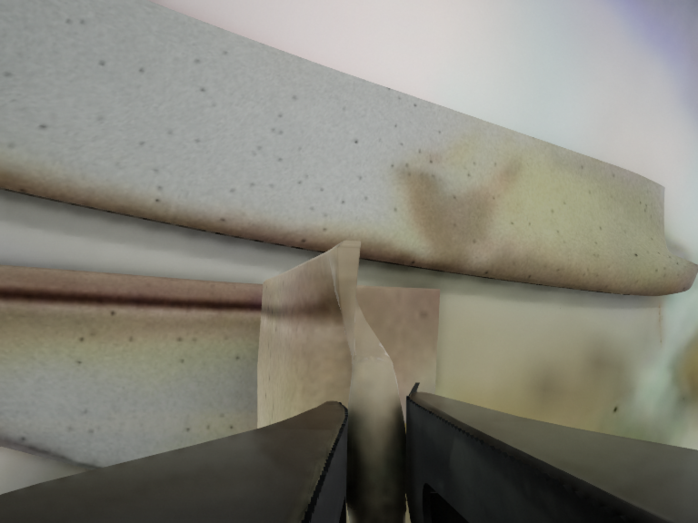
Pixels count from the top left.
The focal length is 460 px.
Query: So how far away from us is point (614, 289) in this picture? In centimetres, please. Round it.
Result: I'd estimate 40 cm.
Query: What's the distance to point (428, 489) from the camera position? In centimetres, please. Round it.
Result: Maybe 6 cm.
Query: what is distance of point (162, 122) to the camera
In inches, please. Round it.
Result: Maybe 10 in.
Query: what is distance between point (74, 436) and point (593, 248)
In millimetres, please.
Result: 395 mm or so.
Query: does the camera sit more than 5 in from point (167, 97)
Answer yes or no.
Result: yes
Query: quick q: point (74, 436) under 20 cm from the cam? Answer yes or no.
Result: no
